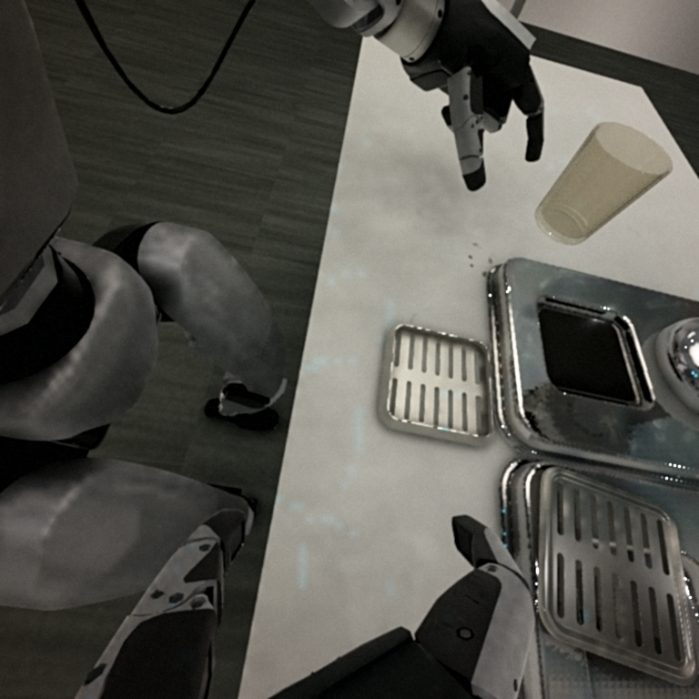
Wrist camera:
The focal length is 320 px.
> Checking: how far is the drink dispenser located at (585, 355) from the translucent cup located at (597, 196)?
approx. 17.6 cm
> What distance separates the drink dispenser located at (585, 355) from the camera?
approx. 31.2 cm
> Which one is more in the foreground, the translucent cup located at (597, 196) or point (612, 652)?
point (612, 652)
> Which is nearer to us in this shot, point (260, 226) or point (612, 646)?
point (612, 646)
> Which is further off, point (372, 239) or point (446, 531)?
point (372, 239)
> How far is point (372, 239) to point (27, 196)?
approx. 27.8 cm
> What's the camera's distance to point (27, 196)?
approx. 12.9 cm
